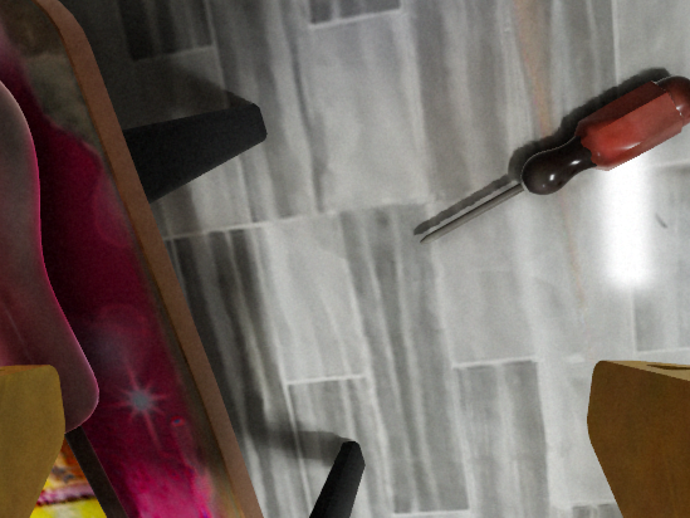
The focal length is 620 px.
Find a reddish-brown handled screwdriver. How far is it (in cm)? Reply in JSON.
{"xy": [624, 132], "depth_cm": 39.0}
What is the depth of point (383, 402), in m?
0.496
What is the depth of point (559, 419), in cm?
48.1
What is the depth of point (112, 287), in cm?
15.9
